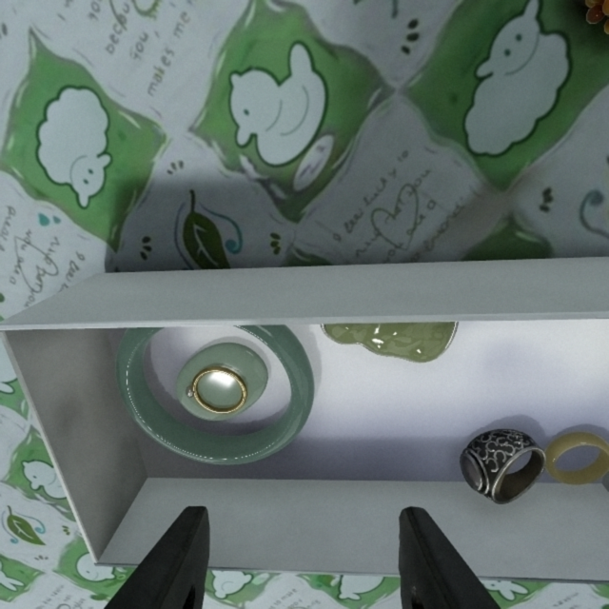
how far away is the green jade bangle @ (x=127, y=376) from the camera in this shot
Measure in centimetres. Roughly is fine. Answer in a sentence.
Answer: Relative to the camera, the green jade bangle @ (x=127, y=376) sits at a depth of 14 centimetres.
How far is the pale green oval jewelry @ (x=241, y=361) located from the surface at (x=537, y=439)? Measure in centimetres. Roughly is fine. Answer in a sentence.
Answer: The real-world distance between the pale green oval jewelry @ (x=241, y=361) and the surface at (x=537, y=439) is approximately 11 centimetres.
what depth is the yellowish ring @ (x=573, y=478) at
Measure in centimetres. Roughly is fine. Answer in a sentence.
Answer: As far as I can tell, the yellowish ring @ (x=573, y=478) is 15 centimetres from the camera.
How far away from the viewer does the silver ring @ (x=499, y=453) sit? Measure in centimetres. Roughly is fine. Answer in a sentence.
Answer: From the lens, the silver ring @ (x=499, y=453) is about 14 centimetres away.
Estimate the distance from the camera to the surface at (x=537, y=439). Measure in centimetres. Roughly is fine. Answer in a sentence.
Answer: The distance between the lens and the surface at (x=537, y=439) is 15 centimetres.
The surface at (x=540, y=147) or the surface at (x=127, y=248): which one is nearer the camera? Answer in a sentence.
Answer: Of the surface at (x=540, y=147) and the surface at (x=127, y=248), the one in front from the camera's view is the surface at (x=540, y=147).
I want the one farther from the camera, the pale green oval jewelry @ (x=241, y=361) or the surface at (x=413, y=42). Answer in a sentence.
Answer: From the camera's viewpoint, the farther of the pale green oval jewelry @ (x=241, y=361) and the surface at (x=413, y=42) is the pale green oval jewelry @ (x=241, y=361).
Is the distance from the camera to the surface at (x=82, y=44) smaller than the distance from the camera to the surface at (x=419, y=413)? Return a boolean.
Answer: True
